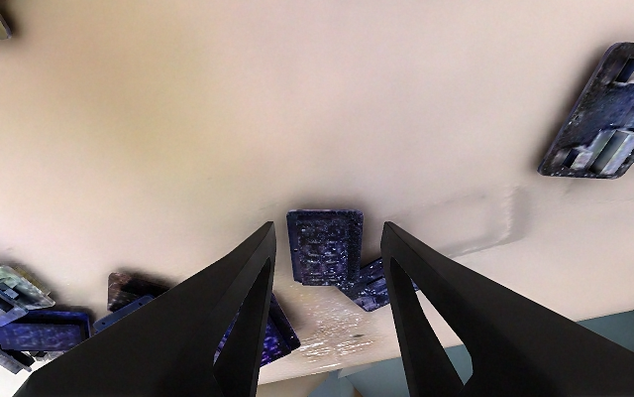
the spot at pixel (26,74) or the spot at pixel (614,226) nearer to camera
The spot at pixel (26,74)

the circuit board at (137,288) or the spot at pixel (244,197) nearer to camera
The spot at pixel (244,197)

the spot at pixel (330,32) or the spot at pixel (306,376) nearer to camera
The spot at pixel (330,32)

what is distance between the circuit board at (137,288) and the spot at pixel (244,197)
(in m)
0.085 m

